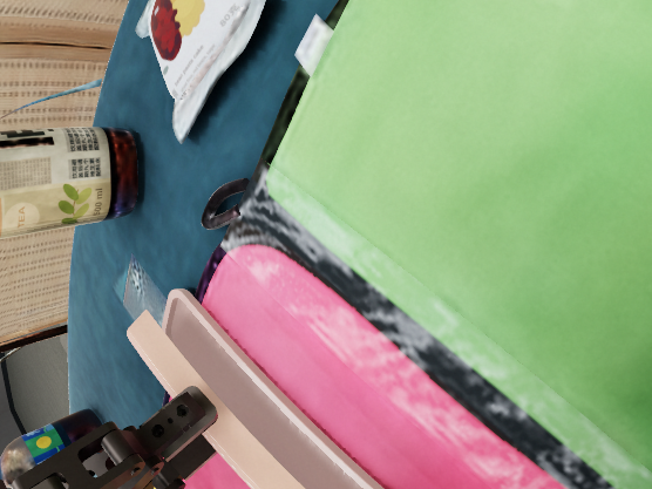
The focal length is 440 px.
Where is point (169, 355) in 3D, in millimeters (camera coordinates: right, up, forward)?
(-88, -59, 226)

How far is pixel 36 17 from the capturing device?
1.644 feet

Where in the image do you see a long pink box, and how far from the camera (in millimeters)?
[196,358], 266 millimeters

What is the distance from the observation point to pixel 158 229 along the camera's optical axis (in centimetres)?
28.0

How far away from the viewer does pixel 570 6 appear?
4.68 inches

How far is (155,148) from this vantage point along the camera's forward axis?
0.272 m

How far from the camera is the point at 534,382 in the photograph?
14.4cm

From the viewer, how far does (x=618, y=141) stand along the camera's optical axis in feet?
0.385

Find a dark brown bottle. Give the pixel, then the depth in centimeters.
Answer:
(92, 177), 25.0 centimeters

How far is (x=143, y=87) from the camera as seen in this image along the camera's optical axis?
0.274 meters

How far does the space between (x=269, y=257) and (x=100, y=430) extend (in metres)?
0.115

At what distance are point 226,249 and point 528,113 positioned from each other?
16.4 centimetres

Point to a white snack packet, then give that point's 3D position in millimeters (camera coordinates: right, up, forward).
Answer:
(195, 28), at (-71, 114, 206)

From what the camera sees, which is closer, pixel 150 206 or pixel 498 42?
pixel 498 42

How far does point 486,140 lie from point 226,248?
0.479 ft

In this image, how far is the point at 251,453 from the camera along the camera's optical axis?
7.72 inches

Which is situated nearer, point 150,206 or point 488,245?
point 488,245

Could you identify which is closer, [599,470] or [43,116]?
[599,470]

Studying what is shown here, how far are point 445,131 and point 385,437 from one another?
0.457ft

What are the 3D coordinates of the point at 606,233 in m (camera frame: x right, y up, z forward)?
(0.093, 0.006, 0.124)
